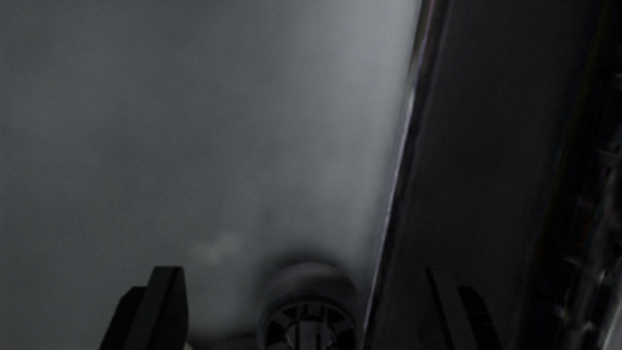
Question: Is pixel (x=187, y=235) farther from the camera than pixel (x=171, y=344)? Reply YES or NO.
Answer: YES.

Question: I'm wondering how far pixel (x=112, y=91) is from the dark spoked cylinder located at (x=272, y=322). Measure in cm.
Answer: 9.5

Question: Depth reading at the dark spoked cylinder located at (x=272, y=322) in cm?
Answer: 22.8

